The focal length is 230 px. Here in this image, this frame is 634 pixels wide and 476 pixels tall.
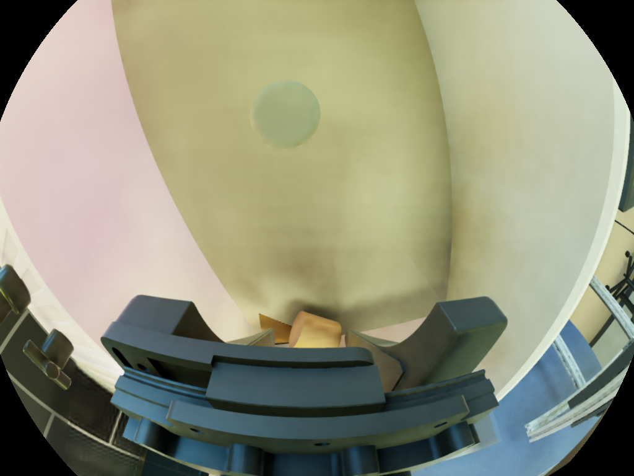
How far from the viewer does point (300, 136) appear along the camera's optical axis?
10.4cm

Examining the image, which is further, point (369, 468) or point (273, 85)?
point (273, 85)

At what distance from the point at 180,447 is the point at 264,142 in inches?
4.65

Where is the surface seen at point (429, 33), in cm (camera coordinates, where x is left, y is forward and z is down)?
(-5.2, 6.9, -9.5)

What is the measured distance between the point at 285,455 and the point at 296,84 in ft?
0.414

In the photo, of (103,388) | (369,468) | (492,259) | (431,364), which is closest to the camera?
(369,468)

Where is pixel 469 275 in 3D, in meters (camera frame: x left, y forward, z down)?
(-0.087, 0.112, 0.021)

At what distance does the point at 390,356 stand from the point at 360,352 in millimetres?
46

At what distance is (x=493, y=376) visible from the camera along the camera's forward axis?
83 millimetres

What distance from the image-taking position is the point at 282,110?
97mm

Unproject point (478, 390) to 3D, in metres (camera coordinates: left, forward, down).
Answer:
(-0.033, 0.032, 0.031)

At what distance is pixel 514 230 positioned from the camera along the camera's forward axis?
0.212 feet

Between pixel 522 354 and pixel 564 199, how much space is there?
0.215 feet

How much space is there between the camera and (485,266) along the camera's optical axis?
92 mm

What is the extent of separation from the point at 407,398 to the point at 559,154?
0.070 m

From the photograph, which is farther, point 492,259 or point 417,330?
point 492,259

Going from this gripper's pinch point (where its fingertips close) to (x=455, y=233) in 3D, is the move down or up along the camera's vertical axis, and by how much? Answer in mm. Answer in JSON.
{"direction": "up", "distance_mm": 69}

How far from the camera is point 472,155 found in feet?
0.269

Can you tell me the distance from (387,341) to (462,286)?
0.067 m

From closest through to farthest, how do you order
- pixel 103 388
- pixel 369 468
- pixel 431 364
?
1. pixel 369 468
2. pixel 431 364
3. pixel 103 388

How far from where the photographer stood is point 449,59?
0.067 m

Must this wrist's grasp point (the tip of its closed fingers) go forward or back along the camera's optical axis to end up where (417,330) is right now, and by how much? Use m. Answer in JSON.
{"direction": "back", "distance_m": 0.094}

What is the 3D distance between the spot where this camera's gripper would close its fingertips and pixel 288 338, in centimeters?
4.7

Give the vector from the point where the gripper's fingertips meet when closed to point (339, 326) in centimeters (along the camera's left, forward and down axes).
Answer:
(-2.1, 0.7, -0.3)

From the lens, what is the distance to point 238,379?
0.106 feet

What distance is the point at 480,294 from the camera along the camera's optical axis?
100mm

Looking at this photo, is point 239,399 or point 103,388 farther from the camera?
point 103,388
